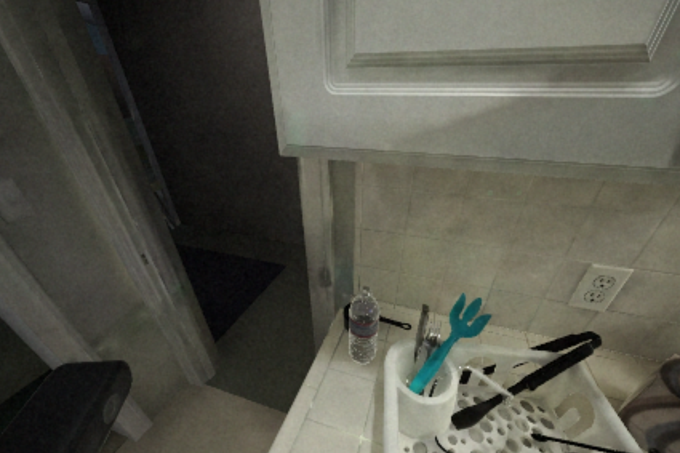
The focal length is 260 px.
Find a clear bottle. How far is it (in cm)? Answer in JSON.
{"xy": [362, 348], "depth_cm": 54.8}
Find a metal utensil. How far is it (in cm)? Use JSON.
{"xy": [423, 328], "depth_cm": 49.4}
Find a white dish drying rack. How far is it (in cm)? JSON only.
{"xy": [412, 408], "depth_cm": 42.0}
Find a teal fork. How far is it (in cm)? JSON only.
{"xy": [442, 351], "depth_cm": 47.1}
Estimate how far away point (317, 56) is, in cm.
23.2
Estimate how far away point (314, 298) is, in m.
0.830
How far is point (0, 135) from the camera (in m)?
0.725
